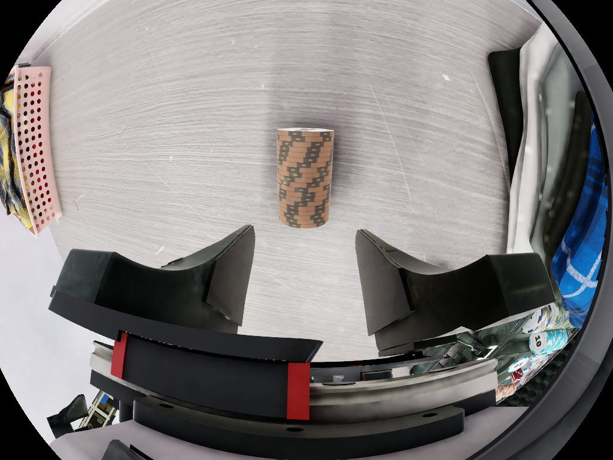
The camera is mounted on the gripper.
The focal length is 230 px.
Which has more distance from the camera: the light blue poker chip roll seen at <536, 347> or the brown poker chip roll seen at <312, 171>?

the light blue poker chip roll

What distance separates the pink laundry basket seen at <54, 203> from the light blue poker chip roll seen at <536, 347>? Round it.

roughly 32 inches

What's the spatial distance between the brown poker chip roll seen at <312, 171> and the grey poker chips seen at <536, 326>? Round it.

roughly 11 inches

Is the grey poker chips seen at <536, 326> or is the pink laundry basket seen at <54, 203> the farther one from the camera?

the pink laundry basket

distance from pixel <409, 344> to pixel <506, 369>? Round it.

roughly 14 inches

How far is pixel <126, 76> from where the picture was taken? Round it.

roughly 6 inches

